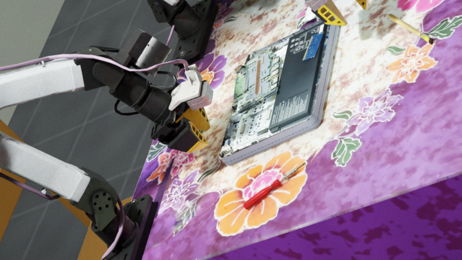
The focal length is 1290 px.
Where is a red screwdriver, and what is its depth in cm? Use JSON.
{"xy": [253, 201], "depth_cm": 219.7}
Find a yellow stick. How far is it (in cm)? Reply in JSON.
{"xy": [399, 21], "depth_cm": 230.1}
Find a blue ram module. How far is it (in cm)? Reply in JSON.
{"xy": [316, 37], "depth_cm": 240.9}
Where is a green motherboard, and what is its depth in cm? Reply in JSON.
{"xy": [242, 90], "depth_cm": 245.3}
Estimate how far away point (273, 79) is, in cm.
239.2
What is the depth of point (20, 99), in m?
2.20
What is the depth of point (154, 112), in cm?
229.0
